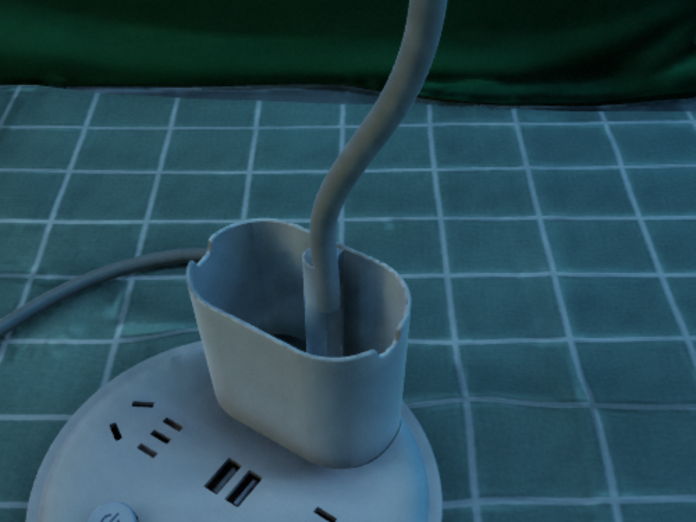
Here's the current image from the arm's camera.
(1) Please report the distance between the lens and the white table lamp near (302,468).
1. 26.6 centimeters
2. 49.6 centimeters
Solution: 1.
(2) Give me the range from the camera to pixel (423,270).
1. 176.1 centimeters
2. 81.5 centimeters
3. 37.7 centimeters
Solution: 3.
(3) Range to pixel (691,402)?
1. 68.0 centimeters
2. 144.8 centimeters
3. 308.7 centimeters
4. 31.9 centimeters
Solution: 4.
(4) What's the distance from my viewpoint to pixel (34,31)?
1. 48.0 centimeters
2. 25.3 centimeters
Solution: 1.
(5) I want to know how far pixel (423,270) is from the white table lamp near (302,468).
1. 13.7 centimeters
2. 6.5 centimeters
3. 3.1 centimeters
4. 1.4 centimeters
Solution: 1.
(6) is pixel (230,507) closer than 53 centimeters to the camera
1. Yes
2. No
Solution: 1.
